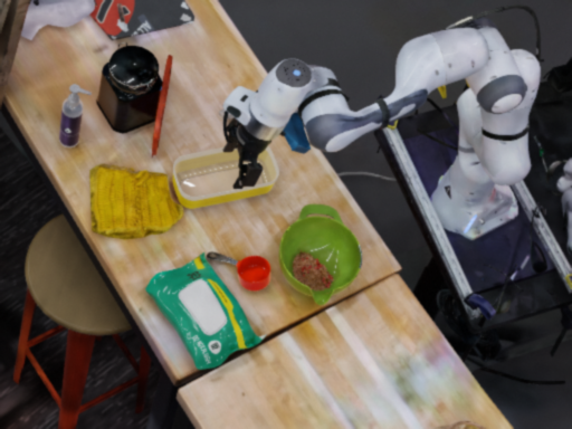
Q1. dist the green bowl at (323,247) to the black canister at (137,103), in m?
A1. 0.53

Q2. dist the stool at (73,273) to the pump bottle at (69,123), in m?
A2. 0.41

Q3. dist the red measuring cup at (249,276) to the yellow cloth at (121,189), in m?
A3. 0.35

Q4. dist point (74,411) to point (63,164), in m?
A4. 0.78

Q5. dist point (396,48) to point (169,115), in m?
A5. 1.63

Q6. dist point (274,216) to point (141,246), in m?
A6. 0.32

Q7. Is the stool at (73,273) more distant from the camera than 7 m? Answer yes or no.
A7. No.

